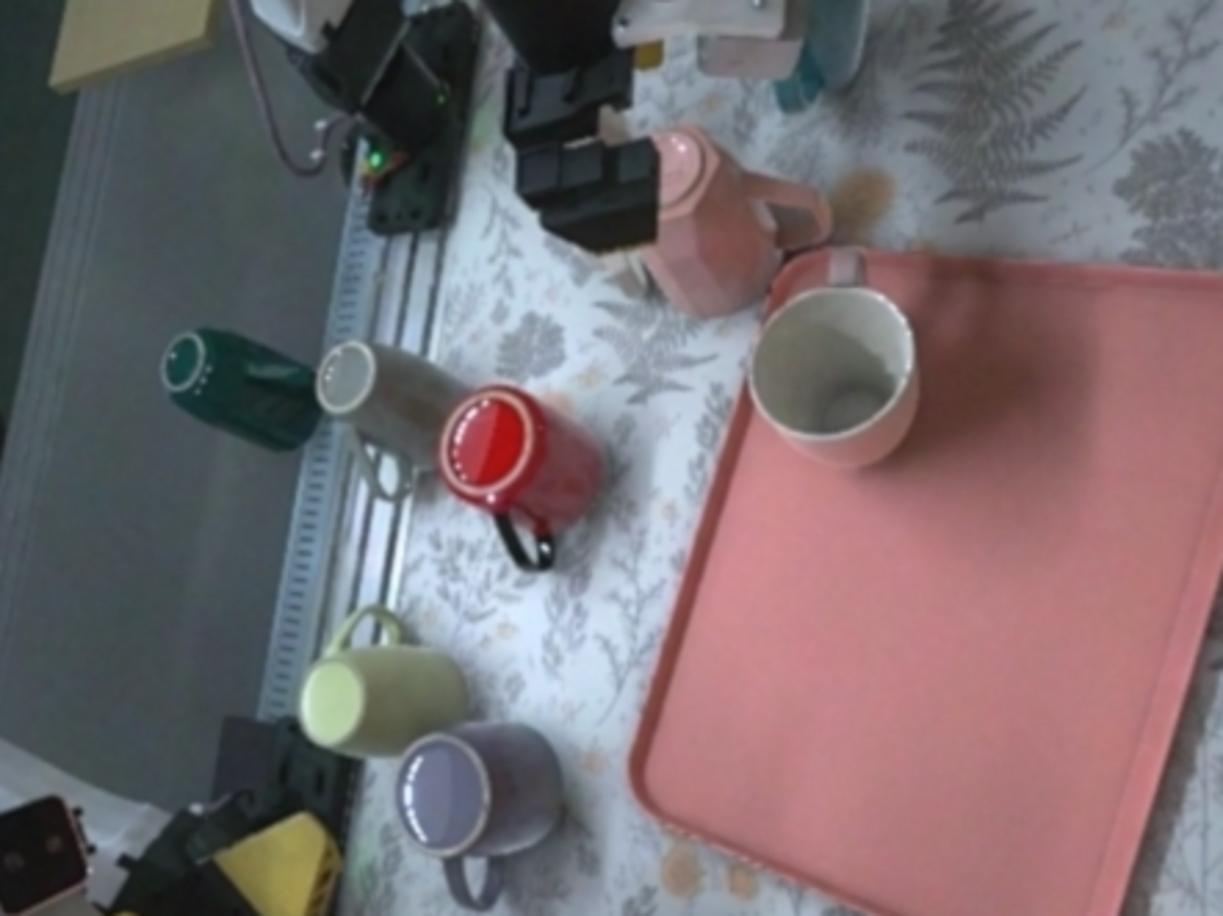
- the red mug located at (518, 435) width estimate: 114 mm
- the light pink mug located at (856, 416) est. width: 90 mm
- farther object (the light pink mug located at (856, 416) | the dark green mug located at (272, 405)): the dark green mug
